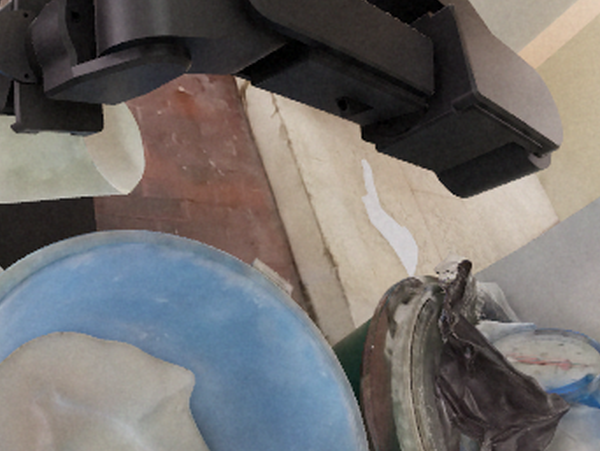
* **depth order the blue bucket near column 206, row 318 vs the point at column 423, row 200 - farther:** The point at column 423, row 200.
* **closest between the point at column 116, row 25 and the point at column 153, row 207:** The point at column 116, row 25.
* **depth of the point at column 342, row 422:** 21.3 in.
